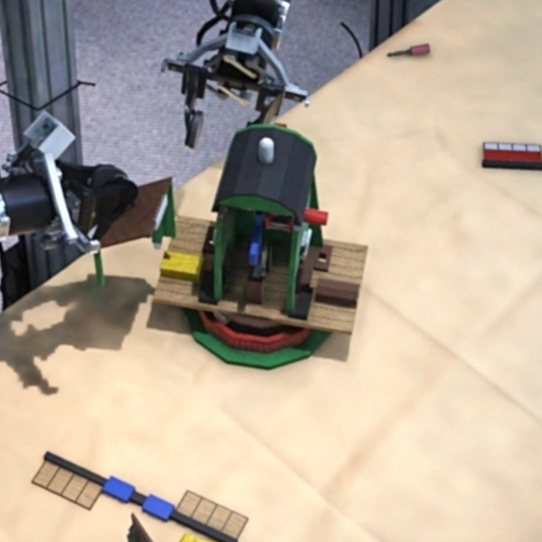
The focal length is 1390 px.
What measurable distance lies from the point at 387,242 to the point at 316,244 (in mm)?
121

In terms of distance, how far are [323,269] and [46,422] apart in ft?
1.113

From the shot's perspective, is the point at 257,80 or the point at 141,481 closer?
the point at 141,481

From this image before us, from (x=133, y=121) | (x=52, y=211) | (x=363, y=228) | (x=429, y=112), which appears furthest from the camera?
(x=133, y=121)

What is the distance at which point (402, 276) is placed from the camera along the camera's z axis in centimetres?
158.3

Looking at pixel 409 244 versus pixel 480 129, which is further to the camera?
pixel 480 129

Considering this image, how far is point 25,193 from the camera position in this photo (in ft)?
4.267

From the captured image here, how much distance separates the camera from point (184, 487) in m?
1.417

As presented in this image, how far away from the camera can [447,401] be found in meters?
1.484

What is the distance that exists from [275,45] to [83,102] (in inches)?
47.57

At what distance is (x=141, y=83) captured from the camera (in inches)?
108.39

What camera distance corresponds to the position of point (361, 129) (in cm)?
171.9

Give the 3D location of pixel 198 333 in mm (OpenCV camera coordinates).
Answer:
(-79, 68, 1521)

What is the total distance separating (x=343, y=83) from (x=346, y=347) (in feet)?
1.327

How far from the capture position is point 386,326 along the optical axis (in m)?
1.541

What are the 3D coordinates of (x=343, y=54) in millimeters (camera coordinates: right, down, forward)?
(147, -441, 2813)

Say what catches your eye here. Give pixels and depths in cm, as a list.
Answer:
- inner sails [84, 494]: 140.7 cm
- wooden platform [182, 278]: 150.0 cm
- mill cap [254, 168]: 136.7 cm

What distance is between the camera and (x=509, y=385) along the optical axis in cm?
149.8
